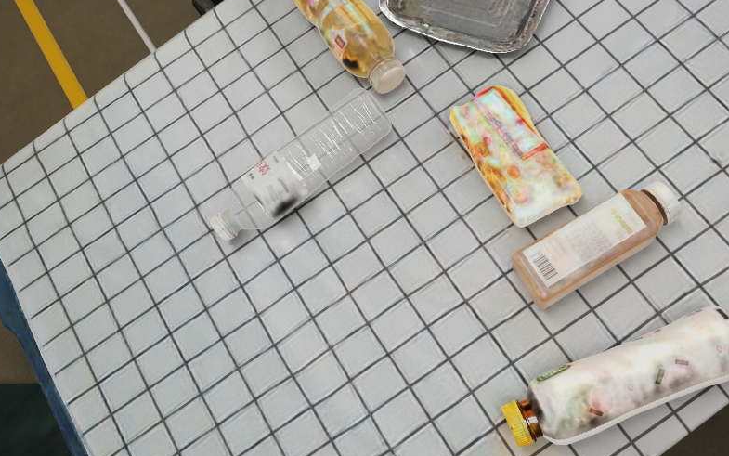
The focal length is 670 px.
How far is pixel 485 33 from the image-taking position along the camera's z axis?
75.9 cm

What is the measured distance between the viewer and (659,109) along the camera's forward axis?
0.70 metres

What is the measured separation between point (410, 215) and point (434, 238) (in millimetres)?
36

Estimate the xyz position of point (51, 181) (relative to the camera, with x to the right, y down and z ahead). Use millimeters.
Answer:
(-383, -57, 826)

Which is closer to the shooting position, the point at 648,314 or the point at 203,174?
the point at 648,314

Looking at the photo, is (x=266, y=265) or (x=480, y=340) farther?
(x=266, y=265)

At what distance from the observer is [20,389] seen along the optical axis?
60.88 inches

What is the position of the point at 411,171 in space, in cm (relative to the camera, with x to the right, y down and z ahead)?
(5.2, -6.2, 73.2)

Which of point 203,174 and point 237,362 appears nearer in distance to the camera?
point 237,362

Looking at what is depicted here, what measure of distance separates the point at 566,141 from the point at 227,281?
39.5 centimetres

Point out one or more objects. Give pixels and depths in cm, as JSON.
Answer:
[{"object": "brown drink bottle", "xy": [618, 216], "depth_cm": 61.8}, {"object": "white bottle", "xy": [651, 358], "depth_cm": 56.9}, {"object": "clear water bottle", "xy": [290, 178], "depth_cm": 69.6}, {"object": "yellow tea bottle", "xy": [329, 4], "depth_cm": 74.4}]

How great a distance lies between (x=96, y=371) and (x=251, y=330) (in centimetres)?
18.1

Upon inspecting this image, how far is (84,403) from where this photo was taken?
0.73 m

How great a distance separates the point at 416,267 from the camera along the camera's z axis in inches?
27.52

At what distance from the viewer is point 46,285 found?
0.78m

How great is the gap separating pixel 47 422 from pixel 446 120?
123.6 centimetres

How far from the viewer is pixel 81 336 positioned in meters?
0.76

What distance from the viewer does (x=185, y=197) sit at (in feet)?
2.56
